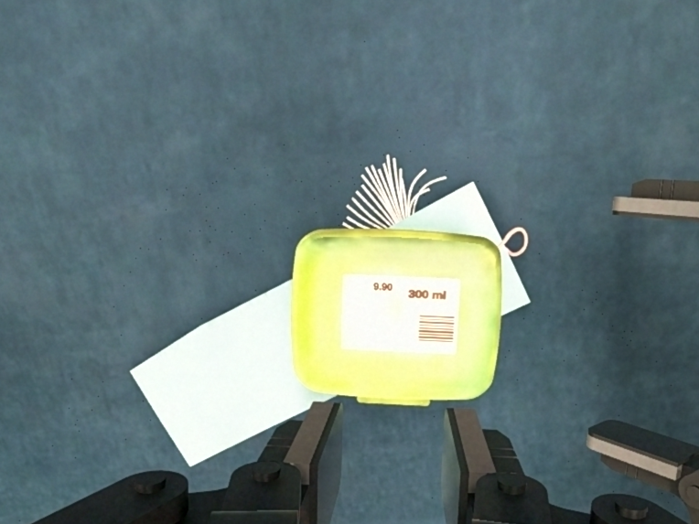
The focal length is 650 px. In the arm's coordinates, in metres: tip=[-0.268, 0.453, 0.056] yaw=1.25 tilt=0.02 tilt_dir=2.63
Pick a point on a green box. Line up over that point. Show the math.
Green box: pixel (421, 307)
Going straight down, the gripper lands at: (398, 333)
Offset right in the picture: about 0.009 m
Offset up in the picture: about 0.011 m
Picture right, in the arm's axes = (cos(yaw), sin(yaw)) = (cos(1.25), sin(1.25)) = (0.315, 0.949)
Picture up, in the arm's axes = (-sin(yaw), cos(yaw)) = (-0.949, 0.315)
Move = offset right * picture right + offset up * picture up = 0.009 * (0.315, 0.949) + 0.011 * (-0.949, 0.315) = (-0.008, 0.012) m
Goal = tip + move = (-0.268, 0.453) + (-0.008, 0.012) = (-0.276, 0.465) m
Distance to move = sqrt((-0.008)^2 + 0.012^2) = 0.014 m
Lined up already (within 0.02 m)? 0.014 < 0.02, so yes
